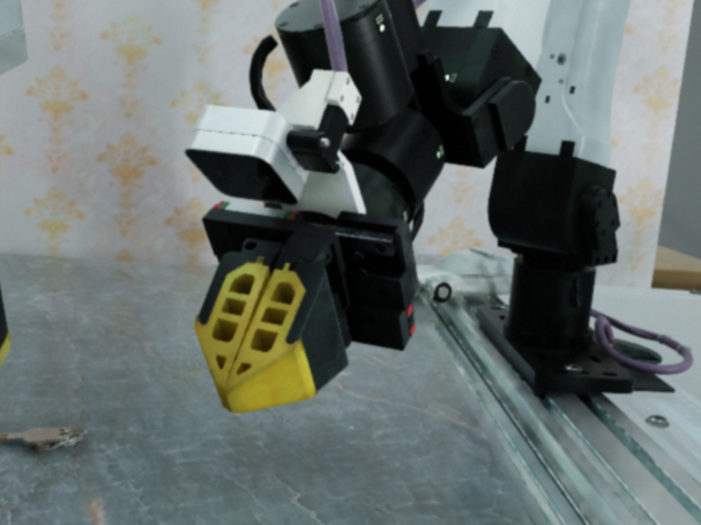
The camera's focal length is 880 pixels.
[request] Which has the larger distance to the camera, the spot at pixel (83, 170) or the silver key seen at (37, 437)?
[reply] From the camera's viewpoint, the farther of the spot at pixel (83, 170) and the silver key seen at (37, 437) is the spot at pixel (83, 170).
[request] Along the viewing direction, how far away is the spot at pixel (536, 36)? Give it in m. A rough figure will do.
[reply] Seen from the camera, the spot at pixel (536, 36) lies at a depth of 0.53 m.
[request] Which is farther from the spot the photo was taken from, the spot at pixel (520, 395) or the spot at pixel (112, 87)?
[reply] Of the spot at pixel (520, 395) and the spot at pixel (112, 87), the more distant from the viewpoint is the spot at pixel (112, 87).
[request] Quick one: depth of the spot at pixel (6, 239)? Give it in m. A rough figure will do.
[reply] The distance between the lens and the spot at pixel (6, 239) is 0.95 m.
[request] Quick sanity check: the spot at pixel (96, 317) more than 0.3 m out from the camera? (yes/no)
[reply] yes
[request] For this image, determine the depth of the spot at pixel (263, 488). Give it in m. A rough figure will do.
[reply] The range from the camera to the spot at pixel (263, 488) is 0.40 m.
